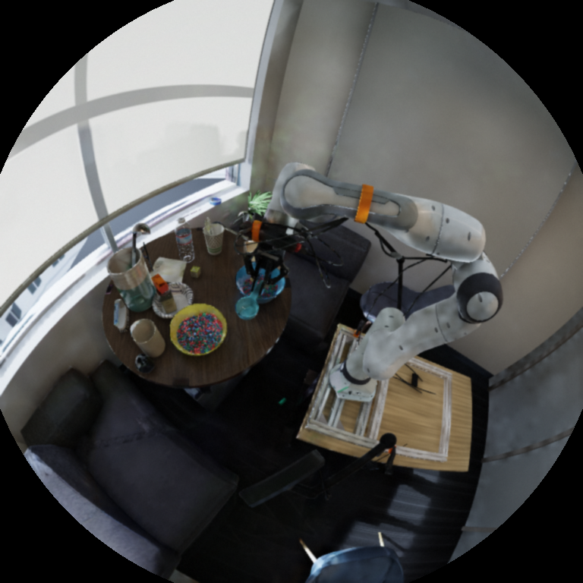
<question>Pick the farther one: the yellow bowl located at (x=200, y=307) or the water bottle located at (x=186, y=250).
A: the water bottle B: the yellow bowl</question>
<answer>A</answer>
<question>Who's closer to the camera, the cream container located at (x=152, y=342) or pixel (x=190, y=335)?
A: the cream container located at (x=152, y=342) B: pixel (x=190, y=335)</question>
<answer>A</answer>
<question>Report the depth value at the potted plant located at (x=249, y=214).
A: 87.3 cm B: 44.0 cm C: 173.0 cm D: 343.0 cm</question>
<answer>C</answer>
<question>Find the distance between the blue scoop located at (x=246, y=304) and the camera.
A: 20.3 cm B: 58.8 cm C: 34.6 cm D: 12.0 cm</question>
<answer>B</answer>
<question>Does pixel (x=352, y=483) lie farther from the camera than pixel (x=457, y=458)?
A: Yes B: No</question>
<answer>A</answer>
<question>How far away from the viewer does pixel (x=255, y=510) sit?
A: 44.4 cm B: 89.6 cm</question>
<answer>B</answer>
